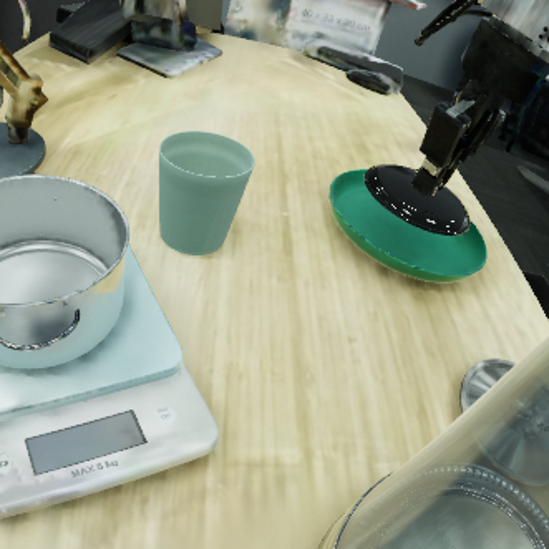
Q1. Tell me how far into the scene the small silver metal pot at 53,249 sits, measured from the camera. No need to be exact.
A1. Roughly 12 in

Q2. What is the depth value of the spot at pixel 360,98? No need to be exact.
A2. Roughly 33 in

Q3. What is the direct line distance between the small silver metal pot at 53,249 and the spot at pixel 354,95? No need to be exact.
A3. Roughly 27 in

Q4. Need the camera-distance difference: the spot at pixel 65,27 minus the spot at pixel 24,110. No need to be exact.
A4. Roughly 12 in

Q5. Pick the nearer of the spot at pixel 357,181 and the spot at pixel 299,281.
A5. The spot at pixel 299,281

Q6. What distance separates the spot at pixel 354,95 from the camera? No need to be exact.
A6. Roughly 33 in

Q7. Camera distance of the spot at pixel 337,95? No need to be exact.
A7. Roughly 32 in

